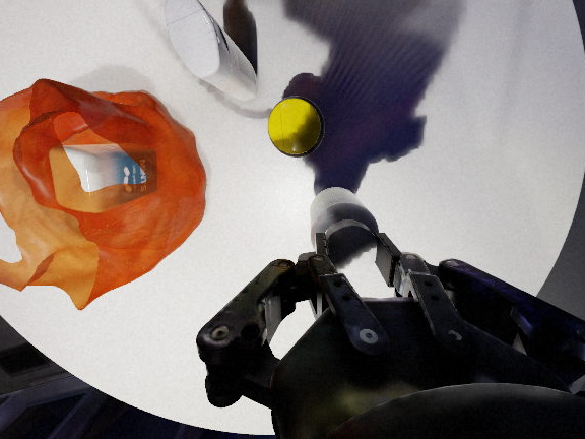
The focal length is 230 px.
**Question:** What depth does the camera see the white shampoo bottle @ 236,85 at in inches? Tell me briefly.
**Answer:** Estimated at 7.8 inches.

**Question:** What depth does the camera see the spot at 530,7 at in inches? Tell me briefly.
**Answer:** Estimated at 8.4 inches.

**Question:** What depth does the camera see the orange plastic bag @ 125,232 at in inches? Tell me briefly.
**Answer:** Estimated at 8.8 inches.

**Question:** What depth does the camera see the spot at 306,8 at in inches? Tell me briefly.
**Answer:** Estimated at 9.1 inches.

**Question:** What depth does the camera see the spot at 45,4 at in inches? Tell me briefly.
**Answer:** Estimated at 9.9 inches.

